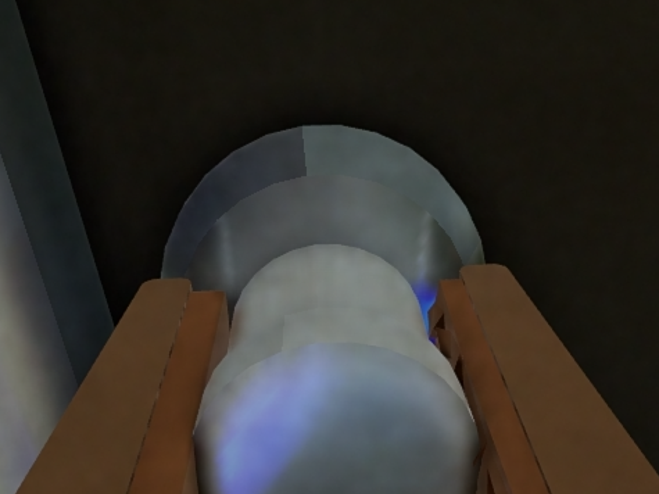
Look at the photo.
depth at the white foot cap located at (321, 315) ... 0.048 metres
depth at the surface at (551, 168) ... 0.086 metres
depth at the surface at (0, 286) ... 0.071 metres
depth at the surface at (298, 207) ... 0.065 metres
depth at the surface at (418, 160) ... 0.071 metres
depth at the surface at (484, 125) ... 0.084 metres
